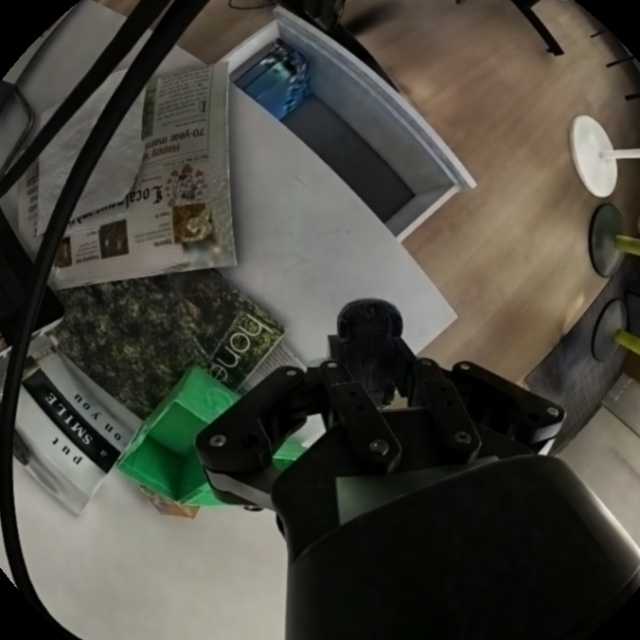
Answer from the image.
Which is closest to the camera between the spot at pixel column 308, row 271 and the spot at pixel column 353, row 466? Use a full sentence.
Measured from the camera, the closer of the spot at pixel column 308, row 271 and the spot at pixel column 353, row 466 is the spot at pixel column 353, row 466.
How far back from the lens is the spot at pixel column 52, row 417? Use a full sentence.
The spot at pixel column 52, row 417 sits 194 mm from the camera.
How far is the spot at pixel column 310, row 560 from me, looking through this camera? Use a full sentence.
The scene depth at the spot at pixel column 310, row 560 is 35 mm.
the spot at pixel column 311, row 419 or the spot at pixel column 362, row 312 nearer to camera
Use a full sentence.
Between the spot at pixel column 311, row 419 and the spot at pixel column 362, row 312, the one closer to the camera is the spot at pixel column 362, row 312.
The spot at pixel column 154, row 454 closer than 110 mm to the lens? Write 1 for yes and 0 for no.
0
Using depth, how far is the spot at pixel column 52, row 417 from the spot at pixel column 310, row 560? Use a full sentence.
The segment joining the spot at pixel column 52, row 417 and the spot at pixel column 310, row 560 has a length of 337 mm.
